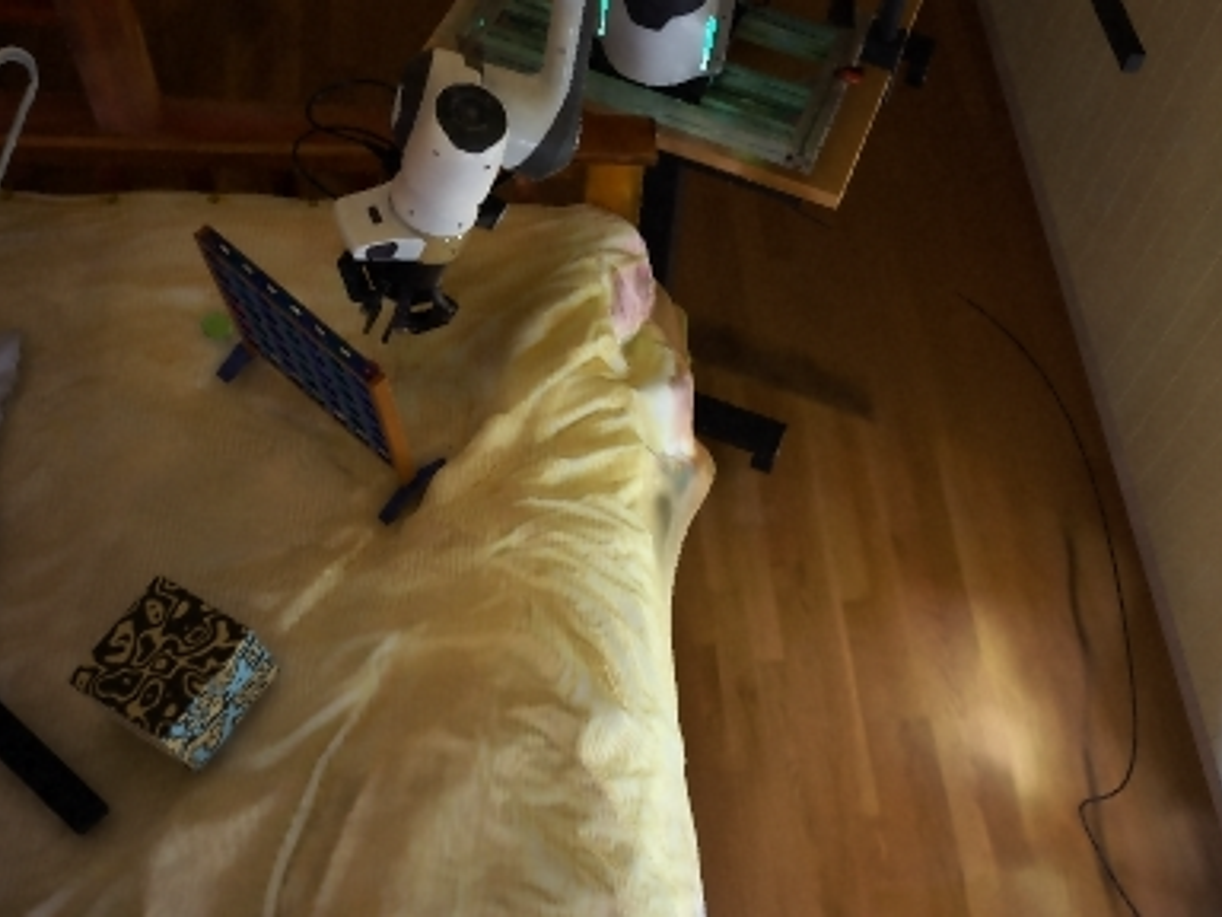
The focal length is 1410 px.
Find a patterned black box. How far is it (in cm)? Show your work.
Location: (173, 654)
Opposite edges: (117, 624), (238, 719)
Span in the image = sqrt((238 - 117)^2 + (719 - 624)^2) = 154 px
Actual span ≈ 14.8 cm
Distance = focal length * actual span / span in the image = 1410 * 14.8 / 154 = 135.5 cm
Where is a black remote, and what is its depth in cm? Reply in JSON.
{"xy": [71, 797], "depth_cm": 132.7}
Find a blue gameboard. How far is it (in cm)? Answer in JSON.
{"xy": [300, 339], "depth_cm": 140.4}
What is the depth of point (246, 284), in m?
1.401
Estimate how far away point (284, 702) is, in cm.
142.4
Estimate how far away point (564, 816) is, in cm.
139.0
